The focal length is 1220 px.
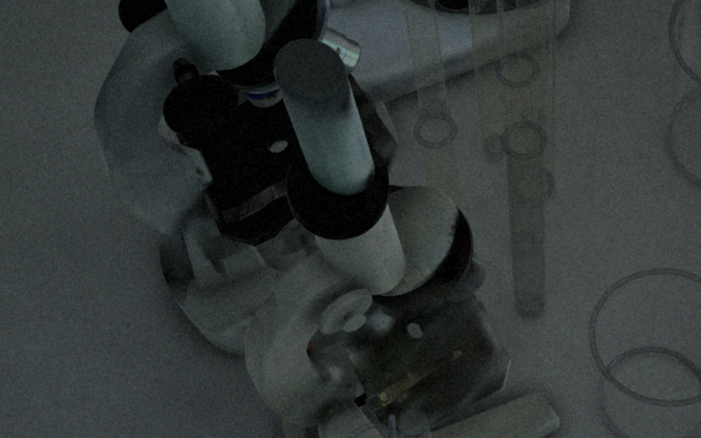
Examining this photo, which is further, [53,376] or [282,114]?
[53,376]

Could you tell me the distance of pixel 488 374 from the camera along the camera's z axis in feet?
1.780

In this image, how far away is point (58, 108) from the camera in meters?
0.755

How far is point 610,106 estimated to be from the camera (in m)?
0.698

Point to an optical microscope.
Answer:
(366, 295)

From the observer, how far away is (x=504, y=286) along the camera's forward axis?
25.65 inches

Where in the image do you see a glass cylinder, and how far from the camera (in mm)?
[440, 125], 544 mm

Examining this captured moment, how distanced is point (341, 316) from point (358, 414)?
3.95 inches

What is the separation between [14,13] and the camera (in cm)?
80.0

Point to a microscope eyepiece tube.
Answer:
(316,130)

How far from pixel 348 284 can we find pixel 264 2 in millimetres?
131

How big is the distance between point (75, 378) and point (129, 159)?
16.4 cm

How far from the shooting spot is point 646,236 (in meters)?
0.654

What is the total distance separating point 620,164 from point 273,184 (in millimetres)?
208

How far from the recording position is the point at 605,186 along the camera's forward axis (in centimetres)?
67.3

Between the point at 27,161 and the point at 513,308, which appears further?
the point at 27,161

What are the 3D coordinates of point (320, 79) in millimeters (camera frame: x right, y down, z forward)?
(-9, -43, 379)

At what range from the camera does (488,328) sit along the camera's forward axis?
55.3 cm

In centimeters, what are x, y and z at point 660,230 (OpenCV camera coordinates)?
(16.5, 0.6, 65.5)

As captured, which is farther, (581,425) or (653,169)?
(653,169)

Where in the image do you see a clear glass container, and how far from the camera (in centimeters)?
(653, 385), 61.2 centimeters
